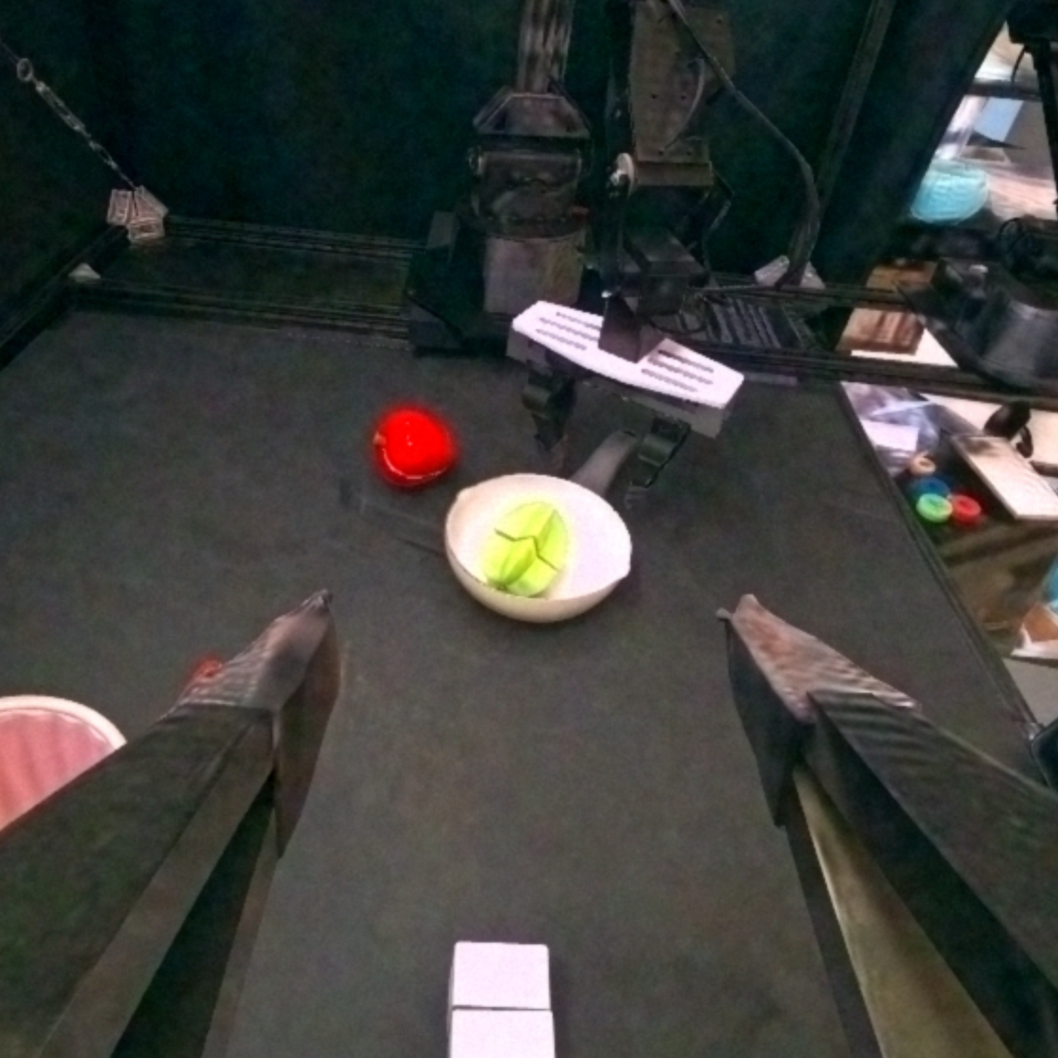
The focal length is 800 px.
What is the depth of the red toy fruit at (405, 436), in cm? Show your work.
Real size: about 5.4 cm
Opposite edges: (387, 418), (440, 471)
Size in pixels = sqrt((440 - 387)^2 + (471 - 418)^2) = 75 px
Distance from the camera = focal length * real size / size in pixels = 800 * 5.4 / 75 = 57.6 cm
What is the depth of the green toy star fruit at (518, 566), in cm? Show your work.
Real size: about 4.9 cm
Opposite edges: (480, 561), (558, 572)
Size in pixels = sqrt((558 - 480)^2 + (572 - 561)^2) = 79 px
Distance from the camera = focal length * real size / size in pixels = 800 * 4.9 / 79 = 49.6 cm
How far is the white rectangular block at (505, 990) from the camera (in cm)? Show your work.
Real size: about 3.8 cm
Opposite edges: (449, 990), (548, 990)
Size in pixels = 548 - 449 = 99 px
Distance from the camera = focal length * real size / size in pixels = 800 * 3.8 / 99 = 30.7 cm
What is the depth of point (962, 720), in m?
0.466
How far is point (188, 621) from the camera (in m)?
0.471
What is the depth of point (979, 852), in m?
0.071
